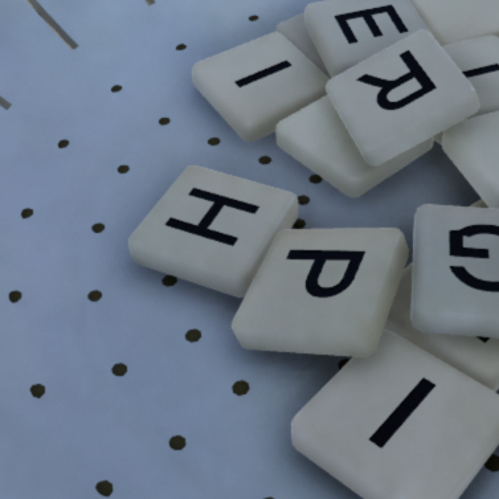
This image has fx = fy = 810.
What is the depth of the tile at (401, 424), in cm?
8.9
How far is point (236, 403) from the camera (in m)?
0.100
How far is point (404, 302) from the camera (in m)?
0.105
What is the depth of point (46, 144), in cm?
13.1
